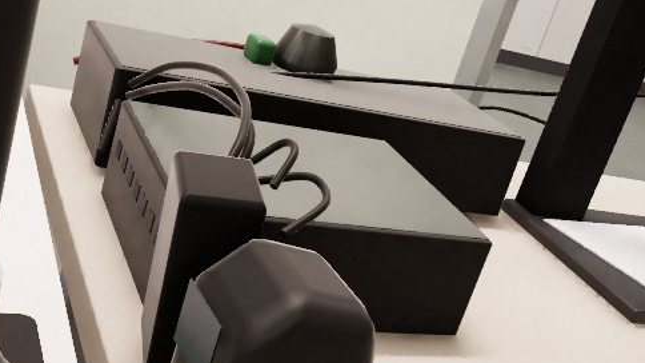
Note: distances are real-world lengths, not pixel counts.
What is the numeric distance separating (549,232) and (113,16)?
0.793 m

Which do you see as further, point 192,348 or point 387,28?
point 387,28

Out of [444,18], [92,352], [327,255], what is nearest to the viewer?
[92,352]

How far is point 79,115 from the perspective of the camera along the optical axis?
1.932ft

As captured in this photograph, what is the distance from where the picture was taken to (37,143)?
580mm

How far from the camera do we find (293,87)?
0.588 m

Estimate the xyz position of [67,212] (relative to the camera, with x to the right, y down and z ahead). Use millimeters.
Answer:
(-135, 17, 481)

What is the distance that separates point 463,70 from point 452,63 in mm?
25

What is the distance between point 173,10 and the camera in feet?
3.911

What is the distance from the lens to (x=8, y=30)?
0.194 meters

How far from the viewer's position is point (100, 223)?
1.576ft

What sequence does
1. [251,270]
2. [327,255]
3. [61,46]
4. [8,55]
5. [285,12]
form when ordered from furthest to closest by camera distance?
[61,46]
[285,12]
[327,255]
[251,270]
[8,55]

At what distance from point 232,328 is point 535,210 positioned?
418 millimetres

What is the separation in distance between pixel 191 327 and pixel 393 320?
16.0 cm

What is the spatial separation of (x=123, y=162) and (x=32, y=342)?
212 millimetres

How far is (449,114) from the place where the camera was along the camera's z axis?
650mm

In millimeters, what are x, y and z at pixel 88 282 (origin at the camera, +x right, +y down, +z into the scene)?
(-109, 47, 424)

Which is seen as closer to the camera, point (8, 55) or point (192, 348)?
point (8, 55)

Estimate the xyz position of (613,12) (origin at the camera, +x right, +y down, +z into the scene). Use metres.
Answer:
(0.203, -0.117, 0.620)

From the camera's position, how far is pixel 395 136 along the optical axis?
603 mm

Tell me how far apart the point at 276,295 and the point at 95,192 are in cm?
24.5

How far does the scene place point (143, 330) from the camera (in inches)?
14.97

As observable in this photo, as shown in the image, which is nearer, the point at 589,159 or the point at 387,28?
the point at 589,159
